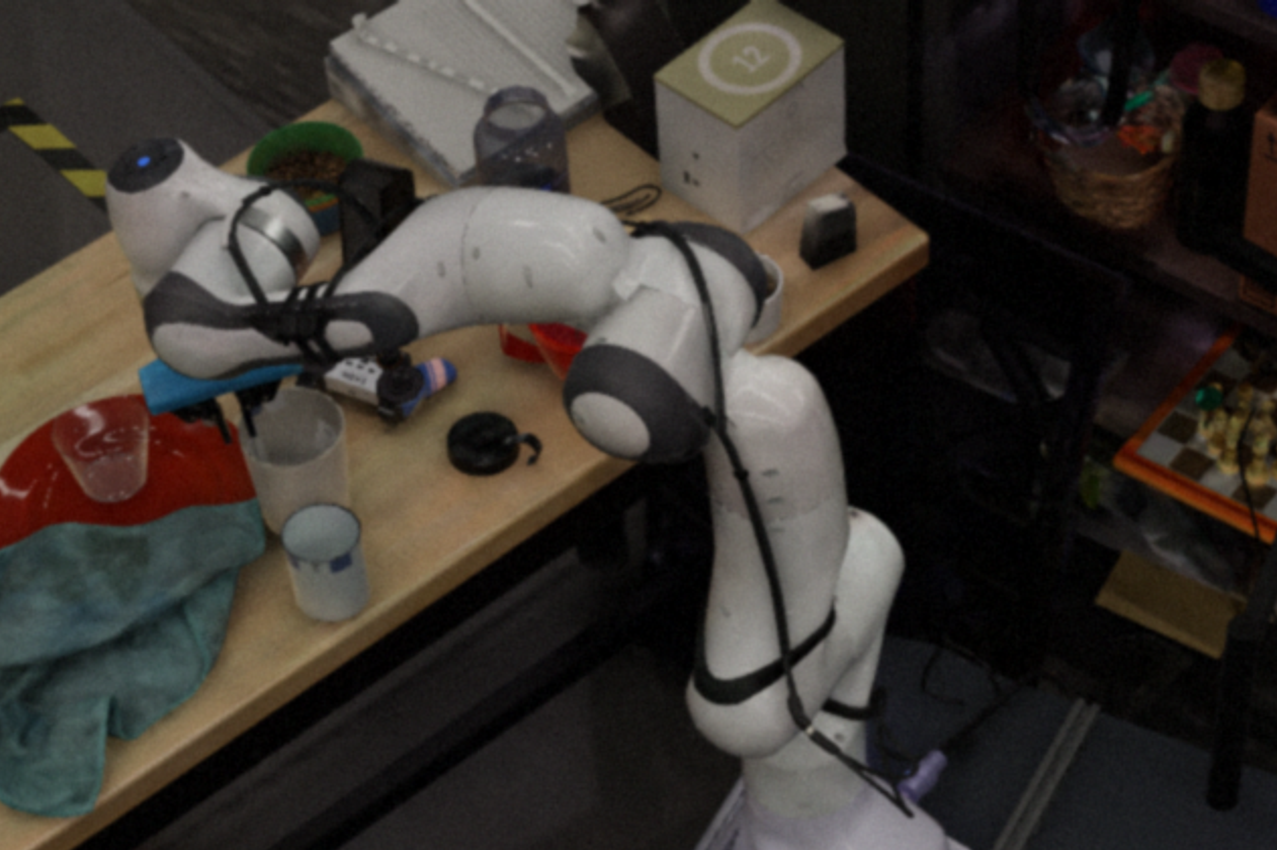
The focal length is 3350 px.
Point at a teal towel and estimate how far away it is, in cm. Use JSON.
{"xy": [112, 632], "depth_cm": 303.4}
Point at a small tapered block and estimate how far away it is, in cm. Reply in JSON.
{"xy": [820, 221], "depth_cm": 329.0}
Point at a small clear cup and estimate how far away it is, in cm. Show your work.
Location: (100, 476)
Edges: (100, 392), (100, 501)
Size in the image = 501 - 392 = 109 px
Physical size ≈ 10.3 cm
Distance from the camera = focal length · physical size / size in the image = 3350 · 10.3 / 109 = 316.6 cm
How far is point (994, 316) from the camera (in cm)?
370.0
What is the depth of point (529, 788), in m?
4.158
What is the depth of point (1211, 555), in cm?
388.6
